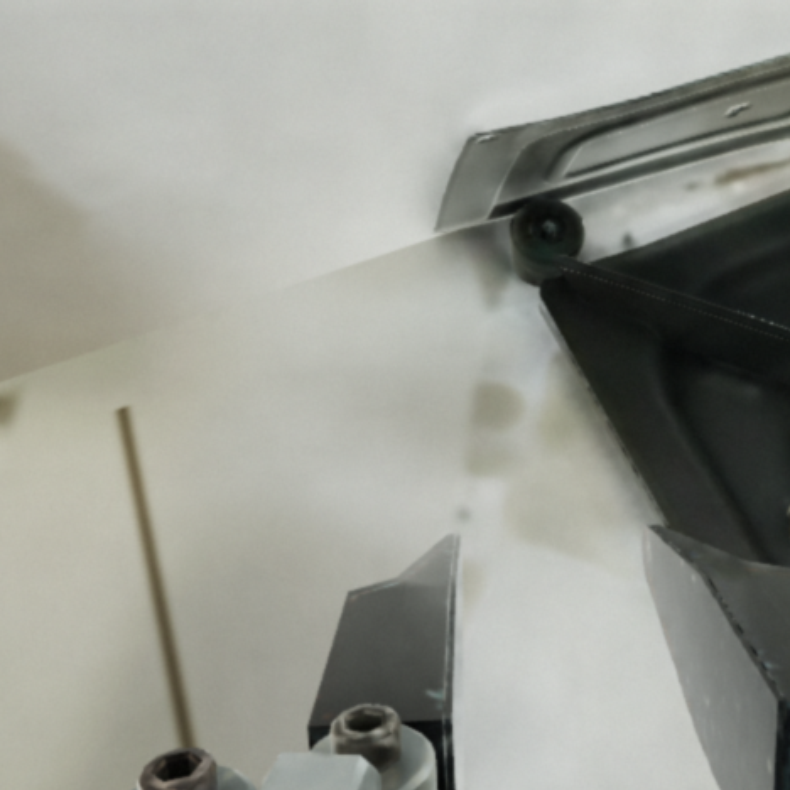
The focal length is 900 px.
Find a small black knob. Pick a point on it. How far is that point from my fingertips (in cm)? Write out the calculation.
Where the fingertips would meet: pixel (552, 547), depth: about 13.5 cm
Small black knob: pixel (557, 220), depth: about 24.0 cm
Forward = object depth - fingertip depth = 24.0 - 13.5 = 10.5 cm
Right of the fingertips: about 0.7 cm
Down from the fingertips: about -7.1 cm
Straight-line distance = sqrt(forward^2 + right^2 + down^2) = sqrt(10.5^2 + 0.7^2 + (-7.1)^2) = 12.7 cm
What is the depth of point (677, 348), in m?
0.24
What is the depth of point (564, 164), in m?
0.22
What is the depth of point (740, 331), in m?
0.23
